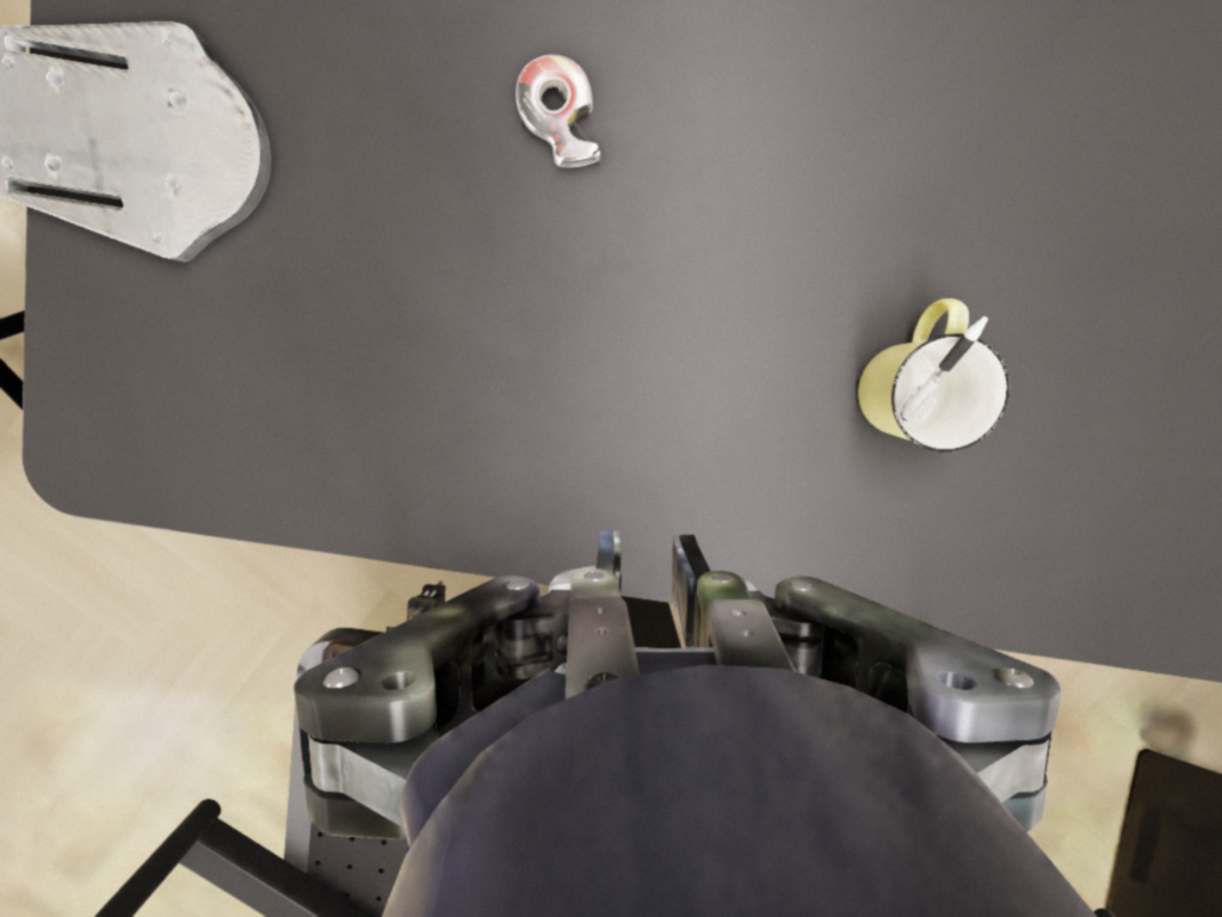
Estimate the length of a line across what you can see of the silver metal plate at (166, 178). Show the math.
Actual size ≈ 18.1 cm
Opposite edges: (135, 22), (135, 247)
Size in pixels = 247 − 22 = 225 px
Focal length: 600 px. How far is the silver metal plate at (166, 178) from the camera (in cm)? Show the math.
Distance from the camera = focal length × actual size / size in pixels = 600 × 18.1 / 225 = 48.3 cm
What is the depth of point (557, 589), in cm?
15.8
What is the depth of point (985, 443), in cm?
58.7
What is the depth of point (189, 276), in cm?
55.3
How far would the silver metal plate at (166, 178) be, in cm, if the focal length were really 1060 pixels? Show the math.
Distance from the camera = focal length × actual size / size in pixels = 1060 × 18.1 / 225 = 85.3 cm
